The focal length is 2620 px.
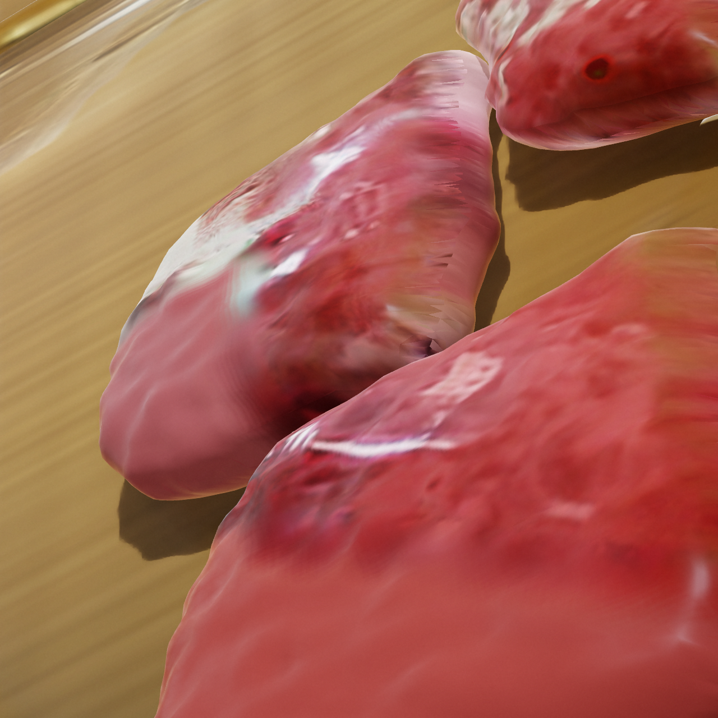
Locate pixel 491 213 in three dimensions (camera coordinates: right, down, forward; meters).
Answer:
(0.047, -0.051, 0.922)

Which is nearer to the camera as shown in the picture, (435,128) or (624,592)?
(624,592)

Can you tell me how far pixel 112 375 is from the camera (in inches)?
37.62

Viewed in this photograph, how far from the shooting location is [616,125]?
3.034 feet

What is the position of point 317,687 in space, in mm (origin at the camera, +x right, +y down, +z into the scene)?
(-11, 87, 693)

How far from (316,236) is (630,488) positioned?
26.7 centimetres

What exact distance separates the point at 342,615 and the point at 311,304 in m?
0.189

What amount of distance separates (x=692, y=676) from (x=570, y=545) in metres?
0.064

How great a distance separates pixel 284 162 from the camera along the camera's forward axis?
39.18 inches

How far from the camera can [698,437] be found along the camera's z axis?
696 mm

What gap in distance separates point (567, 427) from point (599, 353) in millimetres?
34

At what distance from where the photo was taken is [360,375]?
861 mm

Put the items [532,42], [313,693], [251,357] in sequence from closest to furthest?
[313,693] < [251,357] < [532,42]

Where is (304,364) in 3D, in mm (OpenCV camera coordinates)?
(-18, 2, 866)

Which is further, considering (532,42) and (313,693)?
(532,42)

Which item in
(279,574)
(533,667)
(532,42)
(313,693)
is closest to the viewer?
(533,667)

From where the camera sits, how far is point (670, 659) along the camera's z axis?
63.4 cm

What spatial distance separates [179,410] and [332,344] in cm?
6.1

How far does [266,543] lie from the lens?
0.767 m

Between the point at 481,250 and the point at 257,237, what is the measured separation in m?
0.092

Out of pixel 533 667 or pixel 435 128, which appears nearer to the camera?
pixel 533 667

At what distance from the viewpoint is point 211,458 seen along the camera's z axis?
875 mm

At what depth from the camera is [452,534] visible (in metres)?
0.717
